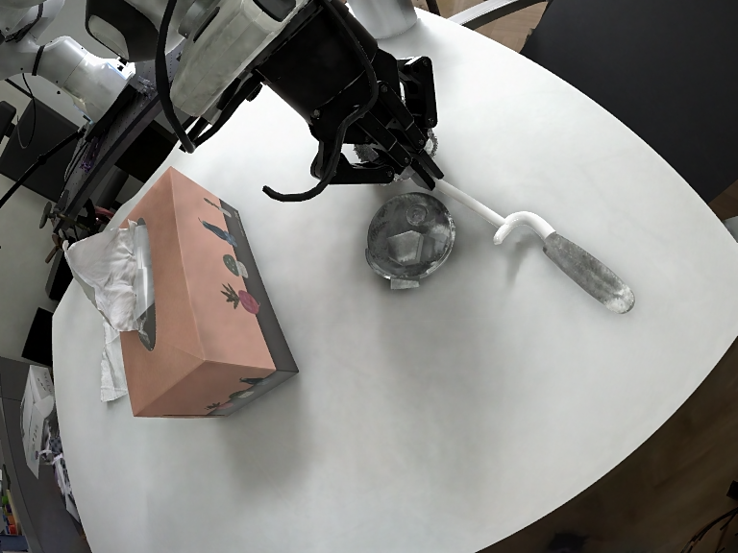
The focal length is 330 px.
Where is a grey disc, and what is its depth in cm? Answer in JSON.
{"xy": [427, 241], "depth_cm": 28.9}
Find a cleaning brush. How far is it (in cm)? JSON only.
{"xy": [610, 298], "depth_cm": 20.2}
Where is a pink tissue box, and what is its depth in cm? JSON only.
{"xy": [237, 348], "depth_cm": 24.6}
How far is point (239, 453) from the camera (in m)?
0.307
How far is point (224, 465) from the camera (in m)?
0.310
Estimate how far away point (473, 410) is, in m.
0.242
